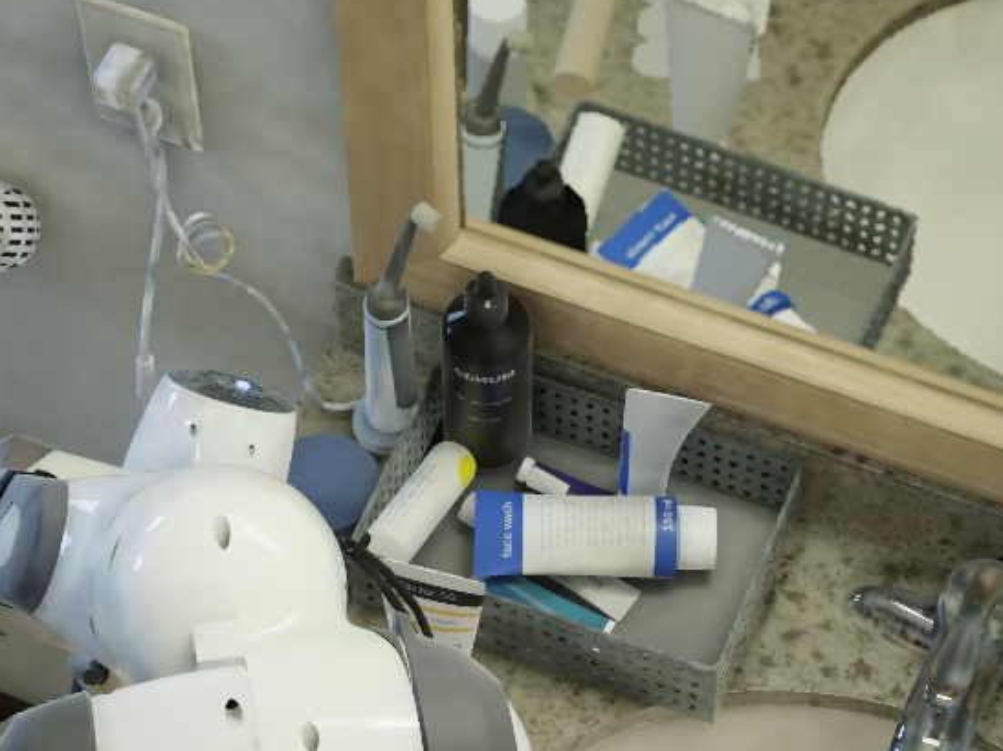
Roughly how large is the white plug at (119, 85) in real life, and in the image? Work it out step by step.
Actual size ≈ 3.7 cm
Edge pixels: (108, 105), (141, 50)
Apparent size = √((141 - 108)² + (105 - 50)²) = 64 px
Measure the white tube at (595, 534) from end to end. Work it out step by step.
Actual size ≈ 12.0 cm
Edge pixels: (475, 533), (678, 535)
Apparent size = √((678 - 475)² + (535 - 533)²) = 203 px
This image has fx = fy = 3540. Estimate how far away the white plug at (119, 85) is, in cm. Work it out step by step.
Distance from the camera = focal length × actual size / apparent size = 3540 × 3.7 / 64 = 204.7 cm
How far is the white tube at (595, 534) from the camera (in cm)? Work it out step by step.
Distance from the camera = focal length × actual size / apparent size = 3540 × 12.0 / 203 = 209.3 cm
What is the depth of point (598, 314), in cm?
203.6
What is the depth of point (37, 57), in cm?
210.8
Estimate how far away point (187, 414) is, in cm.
181.2
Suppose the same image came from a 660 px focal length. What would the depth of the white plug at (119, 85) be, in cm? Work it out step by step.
Distance from the camera = focal length × actual size / apparent size = 660 × 3.7 / 64 = 38.2 cm
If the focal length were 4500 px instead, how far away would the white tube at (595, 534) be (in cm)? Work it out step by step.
Distance from the camera = focal length × actual size / apparent size = 4500 × 12.0 / 203 = 266.0 cm
